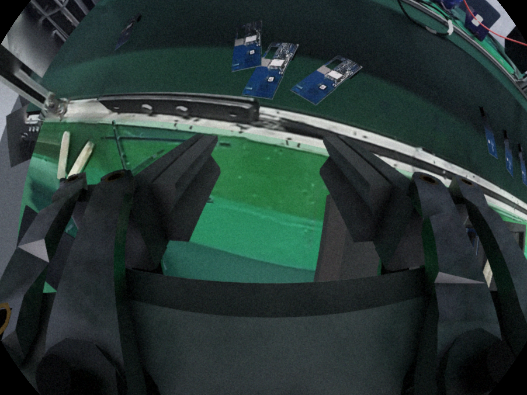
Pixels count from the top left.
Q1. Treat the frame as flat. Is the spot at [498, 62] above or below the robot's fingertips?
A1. Above.

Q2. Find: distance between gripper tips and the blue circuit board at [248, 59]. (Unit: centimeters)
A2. Roughly 17.1 cm.

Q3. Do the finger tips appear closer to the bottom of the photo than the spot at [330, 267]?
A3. No.

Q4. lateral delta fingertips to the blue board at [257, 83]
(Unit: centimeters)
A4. 1.3 cm to the left.

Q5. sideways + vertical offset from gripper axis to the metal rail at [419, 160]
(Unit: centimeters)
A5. 17.9 cm to the right / 2.7 cm down.

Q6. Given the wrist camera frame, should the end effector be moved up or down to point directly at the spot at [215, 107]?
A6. Up.

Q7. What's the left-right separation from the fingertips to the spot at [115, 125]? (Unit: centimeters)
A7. 18.7 cm to the left.

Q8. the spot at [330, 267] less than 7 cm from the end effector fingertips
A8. No.

